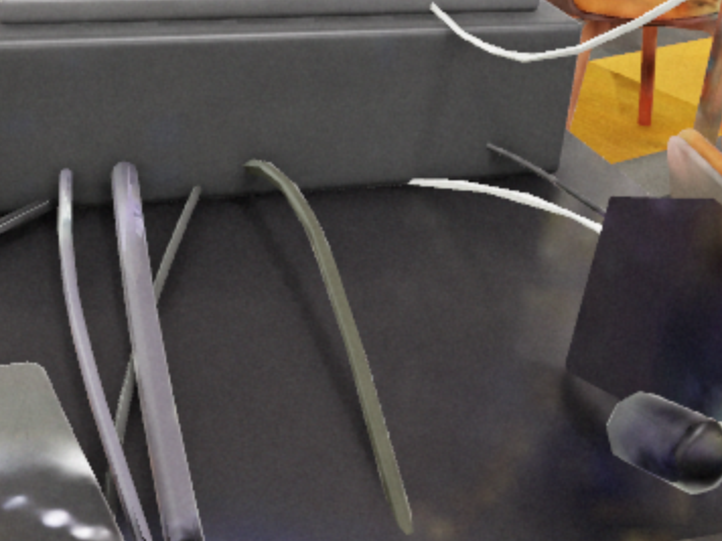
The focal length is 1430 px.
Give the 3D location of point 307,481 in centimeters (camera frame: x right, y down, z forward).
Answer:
(-2.2, 8.4, 56.9)

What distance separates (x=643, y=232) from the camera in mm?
597

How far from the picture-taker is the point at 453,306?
715mm

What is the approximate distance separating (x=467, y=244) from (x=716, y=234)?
0.244 m

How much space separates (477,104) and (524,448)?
0.290m

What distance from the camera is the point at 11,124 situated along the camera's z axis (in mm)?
741

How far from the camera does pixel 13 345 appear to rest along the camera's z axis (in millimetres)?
645

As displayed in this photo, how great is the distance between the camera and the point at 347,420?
2.008 feet

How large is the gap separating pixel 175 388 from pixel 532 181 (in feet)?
1.069

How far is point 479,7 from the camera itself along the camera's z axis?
2.730 feet

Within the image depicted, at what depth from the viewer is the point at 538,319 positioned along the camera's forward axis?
711 mm

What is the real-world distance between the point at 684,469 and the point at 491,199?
14.00 inches

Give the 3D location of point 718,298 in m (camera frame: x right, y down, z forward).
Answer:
(0.139, 0.011, 0.554)

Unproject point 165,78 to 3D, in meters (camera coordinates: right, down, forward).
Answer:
(-0.102, -0.100, 0.761)

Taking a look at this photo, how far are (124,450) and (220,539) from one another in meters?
0.070

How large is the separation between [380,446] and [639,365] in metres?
0.119

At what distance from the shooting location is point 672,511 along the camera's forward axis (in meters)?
0.571

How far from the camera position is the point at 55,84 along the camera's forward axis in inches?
29.16
